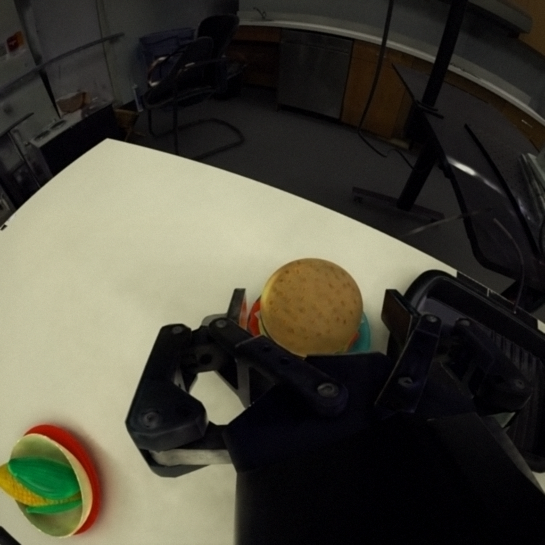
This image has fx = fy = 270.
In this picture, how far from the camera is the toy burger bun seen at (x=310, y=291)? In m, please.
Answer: 0.157 m
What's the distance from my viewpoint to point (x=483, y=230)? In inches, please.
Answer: 10.7 in
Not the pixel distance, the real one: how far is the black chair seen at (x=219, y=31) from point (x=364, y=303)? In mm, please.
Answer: 1935 mm
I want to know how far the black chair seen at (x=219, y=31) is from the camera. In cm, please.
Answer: 124.0 cm
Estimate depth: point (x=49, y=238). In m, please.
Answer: 0.265 m
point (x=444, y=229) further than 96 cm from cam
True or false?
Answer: true
